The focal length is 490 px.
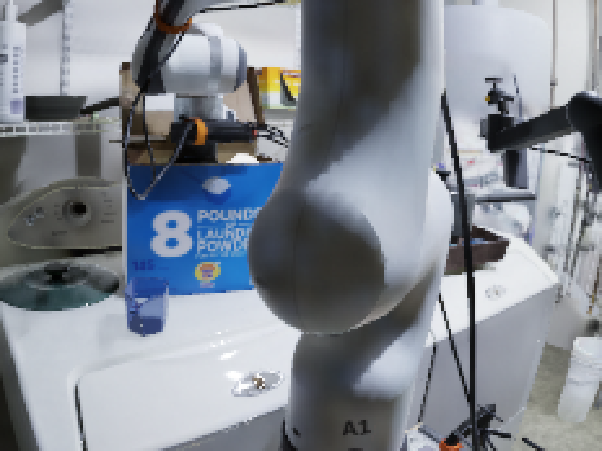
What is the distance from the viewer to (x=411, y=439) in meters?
0.650

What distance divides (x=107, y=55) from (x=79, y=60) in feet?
0.297

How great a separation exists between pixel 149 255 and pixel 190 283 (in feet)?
0.307

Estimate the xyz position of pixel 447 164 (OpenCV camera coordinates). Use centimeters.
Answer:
(59.1, -24.1, 190.9)

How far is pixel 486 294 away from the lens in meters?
1.105

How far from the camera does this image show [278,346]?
0.775 meters

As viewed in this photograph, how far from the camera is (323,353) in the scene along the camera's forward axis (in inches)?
15.35

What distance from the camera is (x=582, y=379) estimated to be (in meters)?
1.888

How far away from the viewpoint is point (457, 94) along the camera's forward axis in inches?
71.87

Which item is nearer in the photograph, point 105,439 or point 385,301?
point 385,301

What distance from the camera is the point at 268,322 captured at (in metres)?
0.816

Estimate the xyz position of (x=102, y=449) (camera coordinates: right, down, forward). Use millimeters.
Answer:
(-246, 287, 542)

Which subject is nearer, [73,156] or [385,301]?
[385,301]

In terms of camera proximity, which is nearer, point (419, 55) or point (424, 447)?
point (419, 55)

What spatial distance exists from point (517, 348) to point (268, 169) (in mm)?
859

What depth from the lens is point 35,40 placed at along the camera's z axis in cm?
112.5

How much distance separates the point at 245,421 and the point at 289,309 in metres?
0.448
